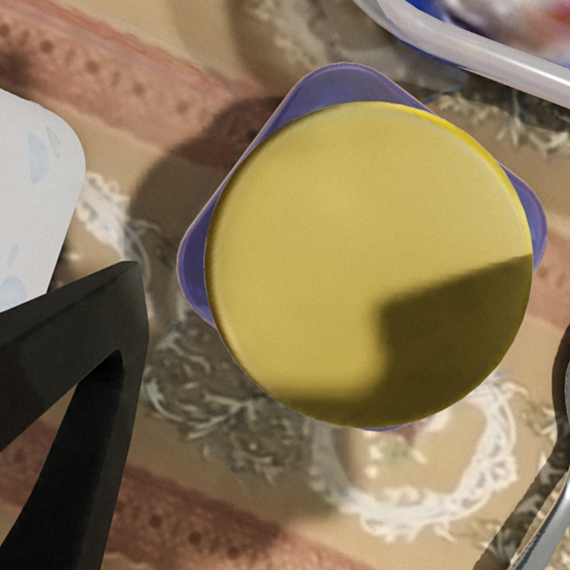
The point at (566,503) — how far ahead of the fingertips along the approach axis? No need to be exact.
Answer:
5 centimeters
sideways + vertical offset from gripper axis to the point at (566,503)
No need to be exact.
Answer:
right 6 centimeters / down 10 centimeters
